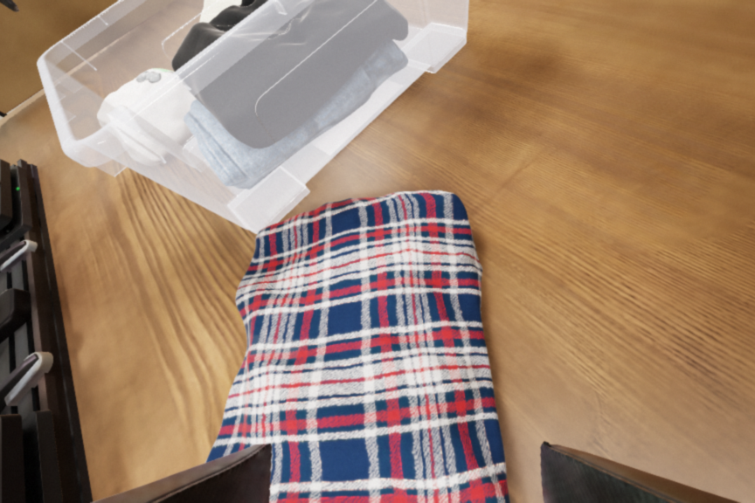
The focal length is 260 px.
The point at column 578, row 412 is on the left or the right of the end effector? right
In camera terms, does the TCP go up or down to point at the point at column 372, row 177? up
Quick one: gripper-relative move to the point at column 314, row 330, all three components? Measure in cm. Leave out the unit. Positive means right and down and forward. [-5.8, -0.9, +10.6]
does the gripper need to shift left to line up with the point at column 372, row 177 yes
Robot self-check: advance 40 cm in gripper direction; still short of the point at column 372, row 177? no
How far in front of the tool tip does the point at column 578, row 412 sit along the tool axis, ignoring sideways offset? Measure in cm. Leave out the unit. 9.4
